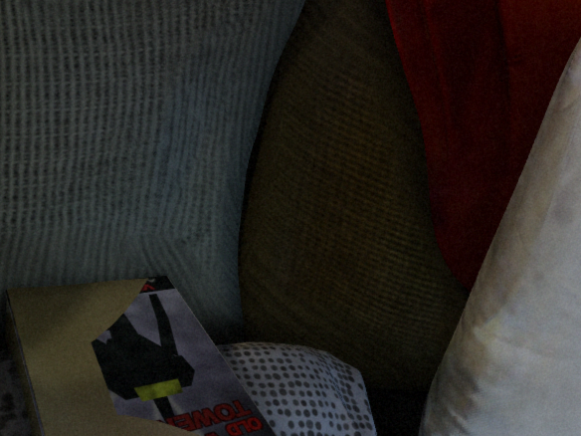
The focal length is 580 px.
Q: Verify: the surface at x=320, y=136 has smaller depth from the camera than the surface at x=562, y=222.
A: no
Q: Let me know the depth of the surface at x=86, y=85.
A: 0.315 m
Q: From the camera's point of view, is the surface at x=549, y=433 or the surface at x=50, y=2 farther away?
A: the surface at x=549, y=433
Q: How far does the camera sit from the surface at x=398, y=231?
A: 0.420 m
Q: Work out how far the surface at x=567, y=306 is from the camera's viewpoint.
A: 0.308 m
Q: So how far is the surface at x=567, y=306 from the surface at x=562, y=222?
A: 0.048 m
